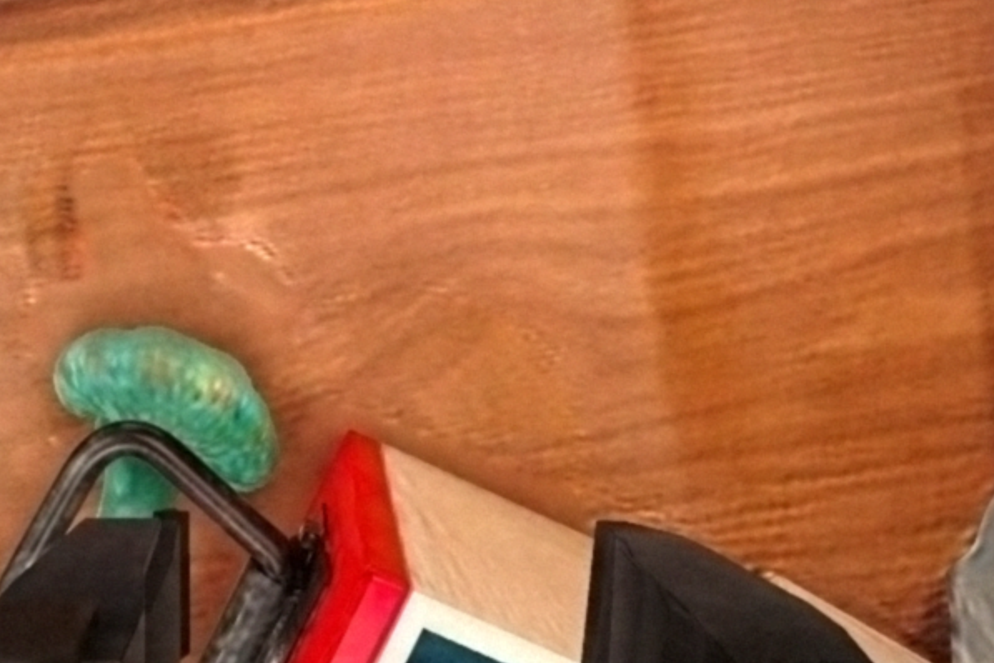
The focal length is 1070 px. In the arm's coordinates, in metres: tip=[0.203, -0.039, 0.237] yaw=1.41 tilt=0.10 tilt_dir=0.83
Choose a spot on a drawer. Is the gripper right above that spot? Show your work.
Drawer: at (297, 622)
Going straight down, the gripper lands at: (343, 342)
Gap right in the image ≈ -0.013 m
Gap up in the image ≈ -0.047 m
Image right, in the arm's axes = (cos(yaw), sin(yaw)) = (cos(1.41), sin(1.41)) = (0.160, 0.987)
Image up, in the arm's axes = (-sin(yaw), cos(yaw)) = (-0.987, 0.160)
Move = gap right × image right + gap up × image up = -0.013 × (0.160, 0.987) + (-0.047) × (-0.987, 0.160) = (0.044, -0.020) m
Goal = tip + move = (0.203, -0.039) + (0.044, -0.020) = (0.247, -0.059) m
Length of the move = √(0.044² + (-0.020)²) = 0.048 m
Lined up (within 0.02 m)? 0.048 ≥ 0.02, so no
